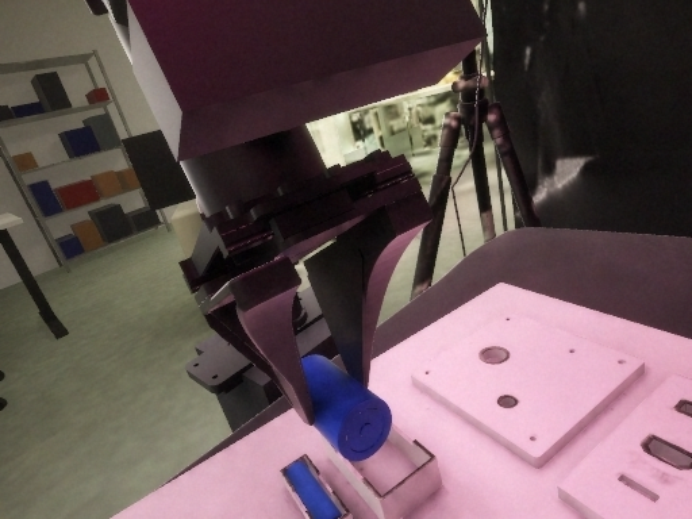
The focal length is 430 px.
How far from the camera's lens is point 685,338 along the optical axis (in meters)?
0.302

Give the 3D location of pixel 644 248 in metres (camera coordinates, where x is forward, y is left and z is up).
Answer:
(0.440, -0.304, 0.012)

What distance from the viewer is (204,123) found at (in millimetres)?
94

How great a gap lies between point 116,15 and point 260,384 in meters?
0.317

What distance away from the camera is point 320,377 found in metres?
0.228

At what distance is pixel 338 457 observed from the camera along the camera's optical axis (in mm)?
259

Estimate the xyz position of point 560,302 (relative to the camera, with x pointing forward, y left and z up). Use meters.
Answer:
(0.379, -0.188, -0.037)

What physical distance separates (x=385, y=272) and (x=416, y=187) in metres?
0.044

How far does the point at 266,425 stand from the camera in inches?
12.80

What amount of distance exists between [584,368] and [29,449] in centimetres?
203.3

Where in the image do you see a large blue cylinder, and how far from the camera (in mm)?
(345, 418), 200 mm

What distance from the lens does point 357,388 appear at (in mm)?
215

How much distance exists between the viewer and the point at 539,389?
279mm

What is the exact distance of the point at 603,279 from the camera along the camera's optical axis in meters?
0.407

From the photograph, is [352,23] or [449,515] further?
[449,515]

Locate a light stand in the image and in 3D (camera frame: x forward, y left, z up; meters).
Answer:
(473,83), at (0.565, -0.167, 0.231)

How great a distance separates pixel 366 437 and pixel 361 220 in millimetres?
109

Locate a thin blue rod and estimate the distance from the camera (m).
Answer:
(300, 475), 0.256 m

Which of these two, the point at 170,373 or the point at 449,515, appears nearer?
the point at 449,515
